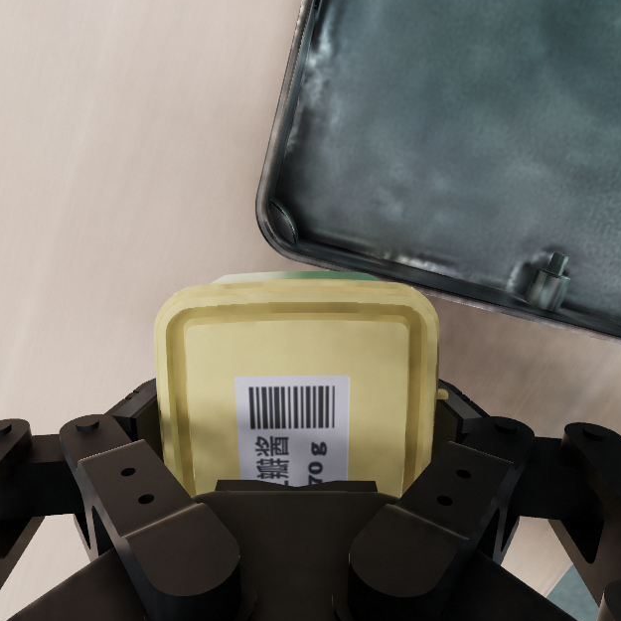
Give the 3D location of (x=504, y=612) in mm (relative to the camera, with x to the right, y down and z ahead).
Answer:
(26, 41, 62)

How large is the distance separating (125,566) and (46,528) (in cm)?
25.3

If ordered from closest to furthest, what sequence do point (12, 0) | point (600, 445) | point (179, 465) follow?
point (600, 445) < point (179, 465) < point (12, 0)

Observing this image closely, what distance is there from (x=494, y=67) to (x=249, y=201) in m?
0.119

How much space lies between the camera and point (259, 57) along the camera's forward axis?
202mm

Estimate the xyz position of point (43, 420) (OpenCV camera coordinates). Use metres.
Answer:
(-0.145, 0.060, 0.246)

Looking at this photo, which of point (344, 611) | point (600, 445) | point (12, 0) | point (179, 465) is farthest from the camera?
point (12, 0)

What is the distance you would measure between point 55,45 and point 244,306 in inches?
6.64

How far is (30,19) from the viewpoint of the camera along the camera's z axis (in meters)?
0.196

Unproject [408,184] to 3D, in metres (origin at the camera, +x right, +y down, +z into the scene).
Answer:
(0.044, -0.057, 0.213)

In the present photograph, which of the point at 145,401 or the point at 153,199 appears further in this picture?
the point at 153,199

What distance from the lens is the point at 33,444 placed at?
0.106 m

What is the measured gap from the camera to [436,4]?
194 millimetres

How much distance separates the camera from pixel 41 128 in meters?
0.207

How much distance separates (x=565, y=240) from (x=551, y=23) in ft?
0.300

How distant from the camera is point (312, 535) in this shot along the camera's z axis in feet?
0.247

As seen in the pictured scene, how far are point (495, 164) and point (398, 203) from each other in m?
0.045

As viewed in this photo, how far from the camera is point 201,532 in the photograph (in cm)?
6.4

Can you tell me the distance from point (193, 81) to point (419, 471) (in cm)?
18.2

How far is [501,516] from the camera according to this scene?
0.087 metres

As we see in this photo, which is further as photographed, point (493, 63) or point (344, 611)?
point (493, 63)

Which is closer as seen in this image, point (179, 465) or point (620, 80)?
point (179, 465)

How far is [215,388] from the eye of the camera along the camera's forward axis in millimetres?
116
